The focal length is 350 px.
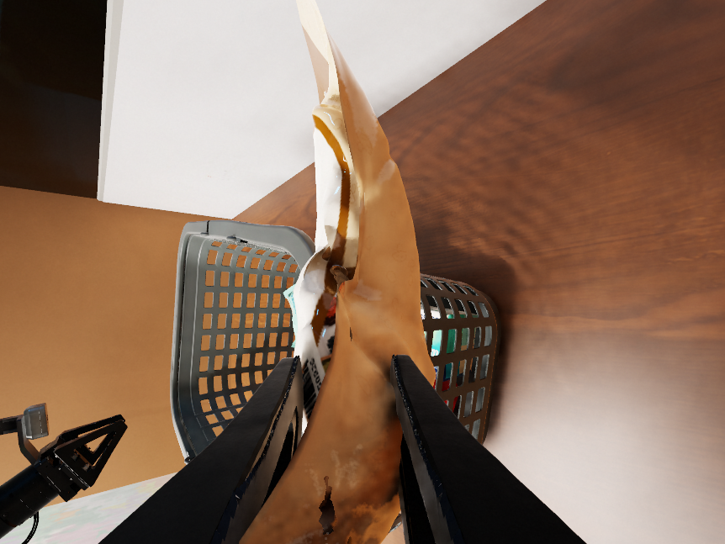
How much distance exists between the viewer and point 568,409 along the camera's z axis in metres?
0.358

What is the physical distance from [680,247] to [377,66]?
39.7 centimetres

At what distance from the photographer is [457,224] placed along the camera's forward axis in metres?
0.472

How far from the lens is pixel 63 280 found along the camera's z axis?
907 mm

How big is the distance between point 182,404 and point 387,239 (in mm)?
546

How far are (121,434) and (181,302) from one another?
0.205m

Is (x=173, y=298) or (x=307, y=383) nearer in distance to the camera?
(x=307, y=383)

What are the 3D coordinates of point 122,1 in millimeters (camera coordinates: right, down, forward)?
(-254, -285, 366)

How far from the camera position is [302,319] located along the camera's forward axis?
0.341 feet

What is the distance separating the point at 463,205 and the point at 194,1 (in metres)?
0.379

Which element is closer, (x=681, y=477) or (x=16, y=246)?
(x=681, y=477)

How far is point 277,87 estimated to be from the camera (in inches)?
20.42

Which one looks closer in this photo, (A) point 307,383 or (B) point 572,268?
(A) point 307,383

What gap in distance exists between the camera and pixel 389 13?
1.316ft

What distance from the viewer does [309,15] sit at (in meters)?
0.140

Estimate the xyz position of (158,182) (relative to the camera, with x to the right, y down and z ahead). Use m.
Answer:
(-0.507, -0.221, 0.856)

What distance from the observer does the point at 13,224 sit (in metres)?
0.859

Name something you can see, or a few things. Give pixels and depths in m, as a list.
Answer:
- grey plastic basket (199, 237): 0.501 m
